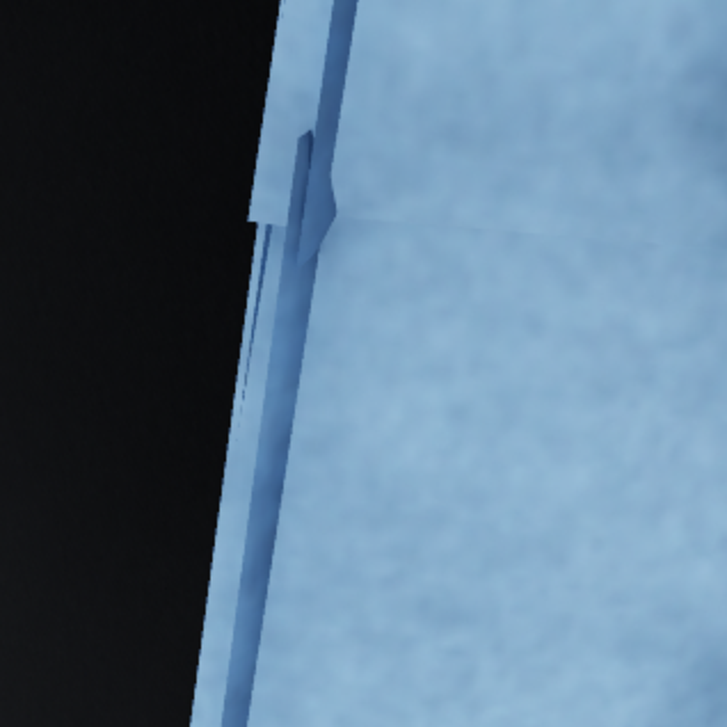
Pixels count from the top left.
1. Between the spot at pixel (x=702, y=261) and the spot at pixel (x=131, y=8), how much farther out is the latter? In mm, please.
133
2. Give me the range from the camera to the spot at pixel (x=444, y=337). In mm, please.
164
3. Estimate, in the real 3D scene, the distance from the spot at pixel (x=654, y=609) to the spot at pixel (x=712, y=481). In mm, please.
14
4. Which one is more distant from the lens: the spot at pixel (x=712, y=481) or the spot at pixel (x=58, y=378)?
spot at pixel (x=58, y=378)
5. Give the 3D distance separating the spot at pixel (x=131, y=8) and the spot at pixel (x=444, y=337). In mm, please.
144
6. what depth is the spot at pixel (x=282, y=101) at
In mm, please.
155
